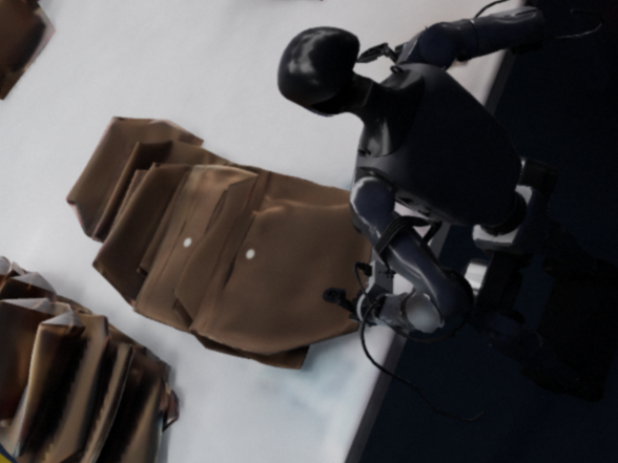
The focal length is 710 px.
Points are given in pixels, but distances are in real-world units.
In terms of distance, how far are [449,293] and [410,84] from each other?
324mm

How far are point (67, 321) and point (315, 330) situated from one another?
2.022 feet

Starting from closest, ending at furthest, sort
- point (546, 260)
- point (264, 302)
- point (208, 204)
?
point (264, 302)
point (208, 204)
point (546, 260)

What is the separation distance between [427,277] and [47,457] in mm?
989

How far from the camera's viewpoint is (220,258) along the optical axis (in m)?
1.48

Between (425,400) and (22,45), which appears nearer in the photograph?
(425,400)

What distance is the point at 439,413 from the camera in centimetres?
120.3

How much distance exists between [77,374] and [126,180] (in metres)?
0.49

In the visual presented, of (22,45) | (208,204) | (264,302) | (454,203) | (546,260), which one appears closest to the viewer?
(454,203)

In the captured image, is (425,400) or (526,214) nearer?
(425,400)

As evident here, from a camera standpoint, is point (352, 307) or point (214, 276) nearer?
point (352, 307)

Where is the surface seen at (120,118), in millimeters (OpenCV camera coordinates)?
(-512, -308, 1935)

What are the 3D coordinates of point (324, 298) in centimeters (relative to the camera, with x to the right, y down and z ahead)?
(2.9, 12.8, 135.4)

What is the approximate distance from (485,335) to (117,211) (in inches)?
36.79

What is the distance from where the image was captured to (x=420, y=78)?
1099 millimetres

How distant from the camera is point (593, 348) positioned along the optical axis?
1860 mm

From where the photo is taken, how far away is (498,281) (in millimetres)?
1343

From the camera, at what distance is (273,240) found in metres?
1.49

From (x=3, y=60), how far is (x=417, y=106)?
7.103ft

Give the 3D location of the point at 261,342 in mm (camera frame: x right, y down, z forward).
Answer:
(-93, 217, 1388)

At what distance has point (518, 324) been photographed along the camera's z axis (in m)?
1.62

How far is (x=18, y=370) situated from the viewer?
1.64 m

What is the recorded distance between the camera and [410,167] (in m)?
1.09
